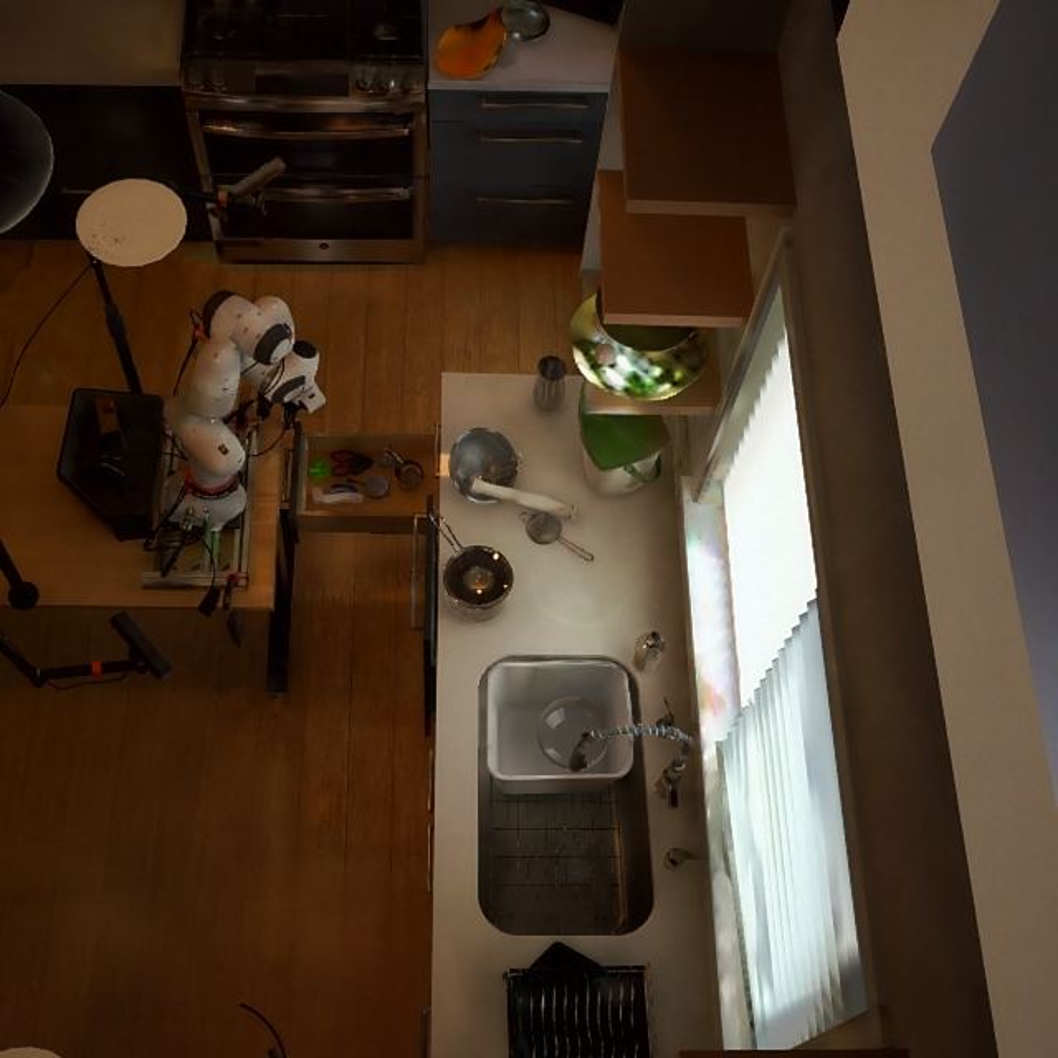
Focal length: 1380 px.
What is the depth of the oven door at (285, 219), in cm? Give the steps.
True size ≈ 73.9 cm
Endpoints: (210, 219), (426, 219)
Size in pixels = 426 − 210 = 216 px
Distance from the camera = focal length × true size ÷ size in pixels = 1380 × 73.9 ÷ 216 = 472.1 cm
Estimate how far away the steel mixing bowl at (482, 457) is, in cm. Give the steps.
True size ≈ 18.8 cm
Endpoints: (464, 496), (495, 431)
Size in pixels = √((495 − 464)² + (496 − 431)²) = 72 px
Distance from the camera = focal length × true size ÷ size in pixels = 1380 × 18.8 ÷ 72 = 360.3 cm
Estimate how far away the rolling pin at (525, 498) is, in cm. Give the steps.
True size ≈ 29.3 cm
Endpoints: (471, 483), (580, 514)
Size in pixels = √((580 − 471)² + (514 − 483)²) = 113 px
Distance from the camera = focal length × true size ÷ size in pixels = 1380 × 29.3 ÷ 113 = 357.8 cm
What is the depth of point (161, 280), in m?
4.97
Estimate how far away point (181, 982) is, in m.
3.88
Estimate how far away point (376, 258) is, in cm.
497.2
